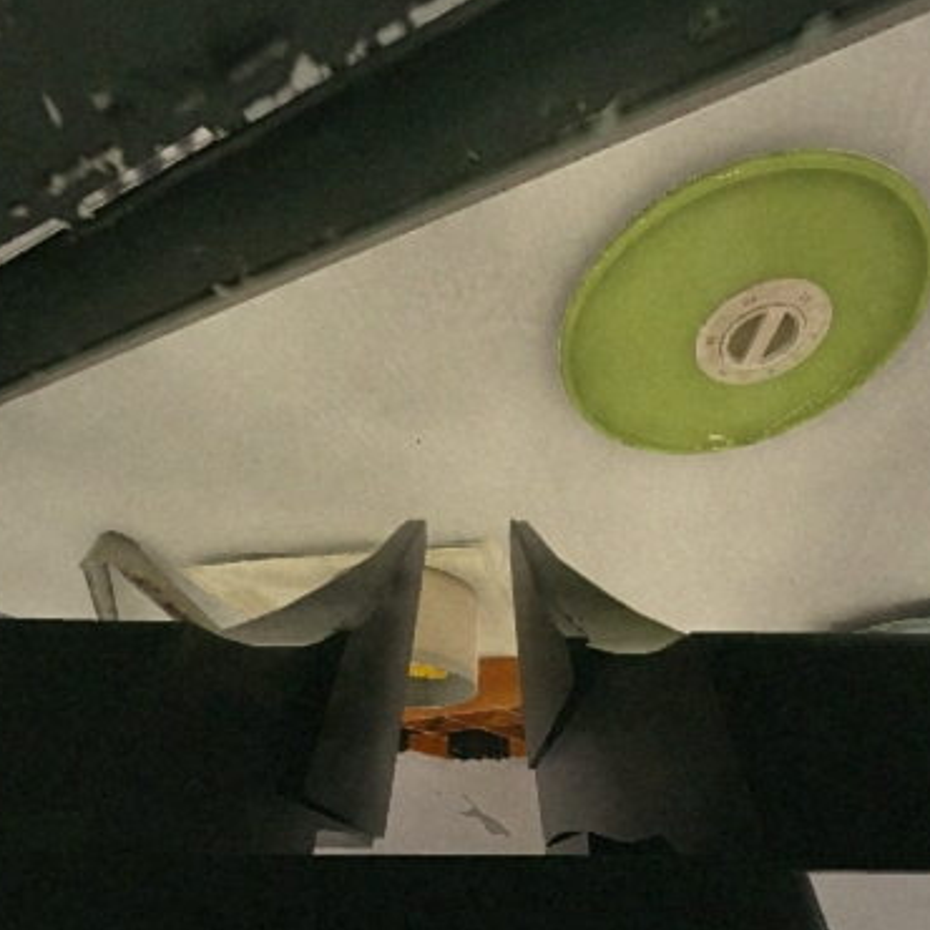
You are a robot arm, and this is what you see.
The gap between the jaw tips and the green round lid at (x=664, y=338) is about 0.098 meters.
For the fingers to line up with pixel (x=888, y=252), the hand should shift 0.127 meters right.
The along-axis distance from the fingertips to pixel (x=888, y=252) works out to 0.062 meters.
